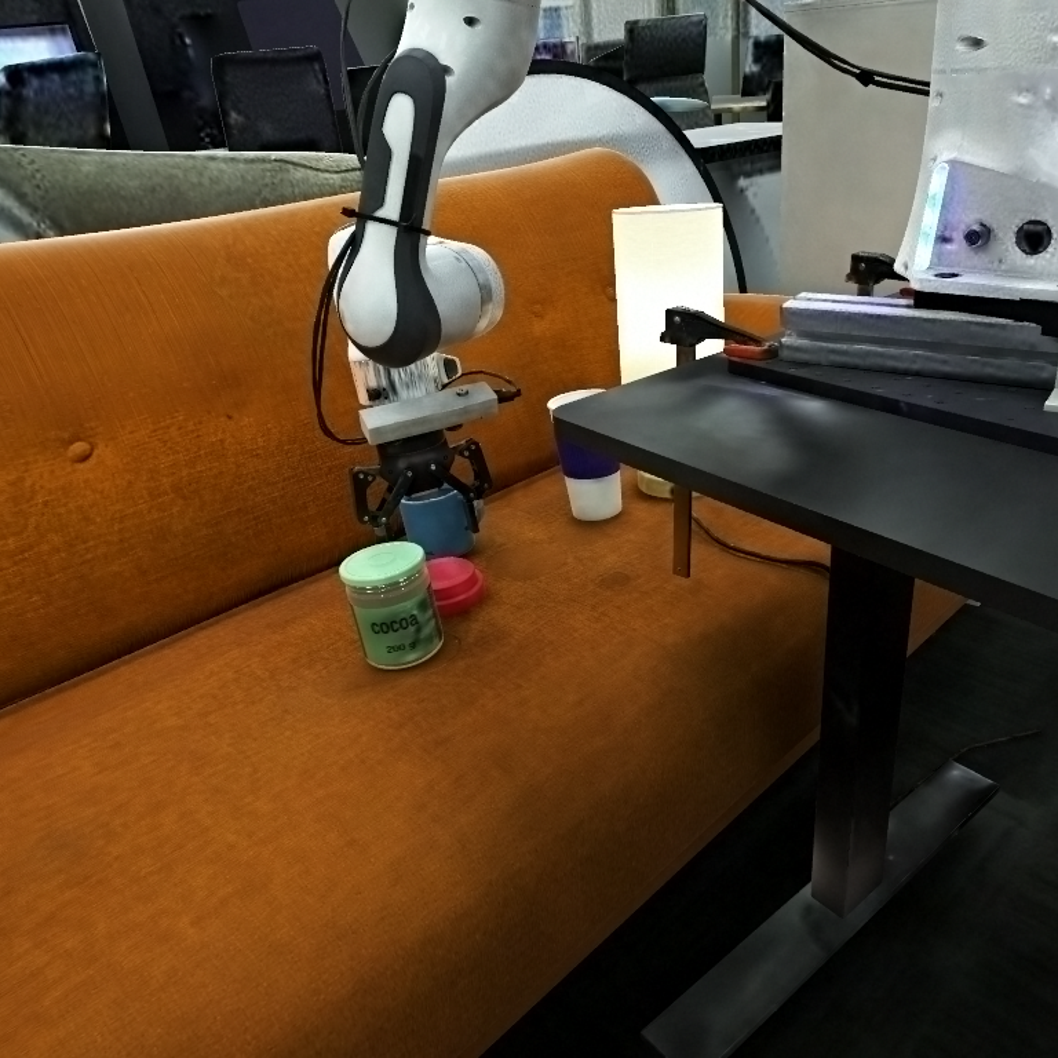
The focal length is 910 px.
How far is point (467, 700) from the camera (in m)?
0.87
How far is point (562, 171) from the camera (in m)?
1.54
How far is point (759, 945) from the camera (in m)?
1.05
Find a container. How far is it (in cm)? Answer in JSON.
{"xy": [408, 627], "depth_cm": 91.2}
